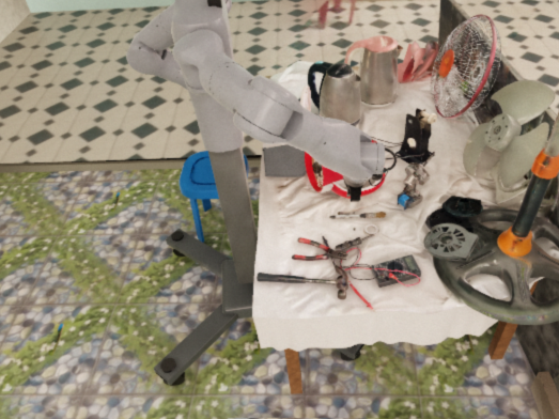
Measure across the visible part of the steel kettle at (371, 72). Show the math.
Real size ≈ 27.1 cm
Edge pixels: (368, 105), (375, 36)
Apparent size = √((375 − 368)² + (105 − 36)²) = 69 px
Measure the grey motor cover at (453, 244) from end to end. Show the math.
Real size ≈ 14.6 cm
Edge pixels: (429, 232), (471, 253)
Apparent size = √((471 − 429)² + (253 − 232)²) = 47 px
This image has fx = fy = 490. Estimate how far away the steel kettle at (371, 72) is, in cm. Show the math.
Depth = focal length × real size / apparent size = 490 × 27.1 / 69 = 192.4 cm
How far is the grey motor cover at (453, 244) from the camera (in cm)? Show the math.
Depth = focal length × real size / apparent size = 490 × 14.6 / 47 = 152.2 cm
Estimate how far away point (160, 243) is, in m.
2.471
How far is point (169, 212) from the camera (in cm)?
262.9
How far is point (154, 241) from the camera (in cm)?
248.3
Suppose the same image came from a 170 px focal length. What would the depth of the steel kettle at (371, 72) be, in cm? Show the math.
Depth = focal length × real size / apparent size = 170 × 27.1 / 69 = 66.8 cm
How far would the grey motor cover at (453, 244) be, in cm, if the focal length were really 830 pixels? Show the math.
Depth = focal length × real size / apparent size = 830 × 14.6 / 47 = 257.8 cm
